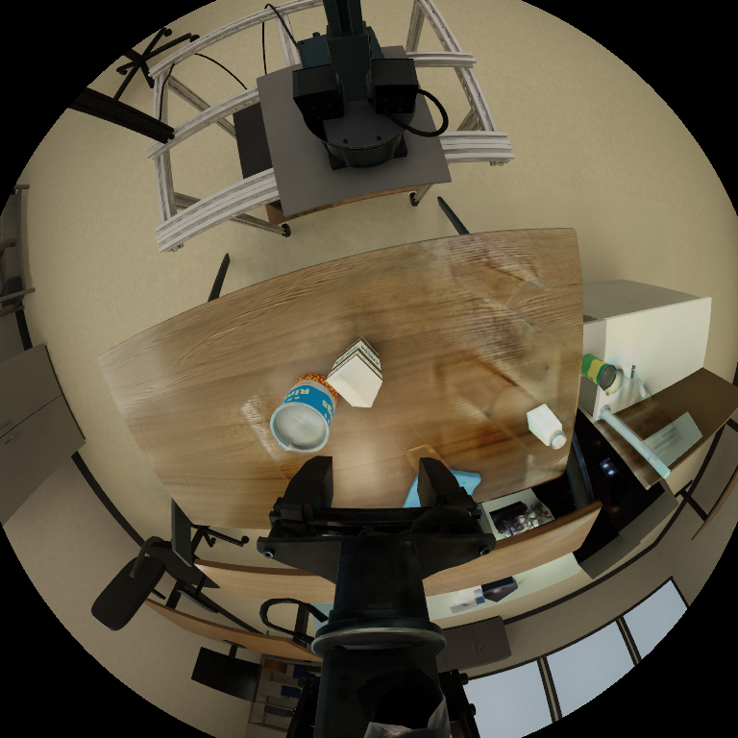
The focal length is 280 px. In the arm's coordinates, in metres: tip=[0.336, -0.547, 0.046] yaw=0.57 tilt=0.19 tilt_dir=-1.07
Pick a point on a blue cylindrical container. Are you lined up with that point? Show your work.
Blue cylindrical container: at (302, 418)
Where the gripper would land: (374, 393)
Error right in the image ≈ -0.079 m
Error up in the image ≈ -0.040 m
Image right, in the arm's axes = (cos(yaw), sin(yaw)) = (cos(0.57), sin(0.57)) = (0.842, 0.540)
Image up, in the arm's axes = (-sin(yaw), cos(yaw)) = (-0.540, 0.842)
Move = error right * image right + error up * image up = -0.079 * (0.842, 0.540) + (-0.040) * (-0.540, 0.842) = (-0.045, -0.076) m
Target = tip + move = (0.336, -0.547) + (-0.045, -0.076) = (0.291, -0.623) m
Length of the move = sqrt((-0.045)^2 + (-0.076)^2) = 0.088 m
Lined up (within 0.02 m)? 0.088 >= 0.02, so no
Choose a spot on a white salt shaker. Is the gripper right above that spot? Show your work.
White salt shaker: at (542, 427)
Where the gripper would land: (374, 393)
Error right in the image ≈ 0.237 m
Error up in the image ≈ -0.080 m
Image right, in the arm's axes = (cos(yaw), sin(yaw)) = (cos(0.57), sin(0.57)) = (0.842, 0.540)
Image up, in the arm's axes = (-sin(yaw), cos(yaw)) = (-0.540, 0.842)
Move = error right * image right + error up * image up = 0.237 * (0.842, 0.540) + (-0.080) * (-0.540, 0.842) = (0.243, 0.061) m
Target = tip + move = (0.336, -0.547) + (0.243, 0.061) = (0.579, -0.486) m
Length of the move = sqrt(0.243^2 + 0.061^2) = 0.251 m
Lined up (within 0.02 m)? 0.251 >= 0.02, so no
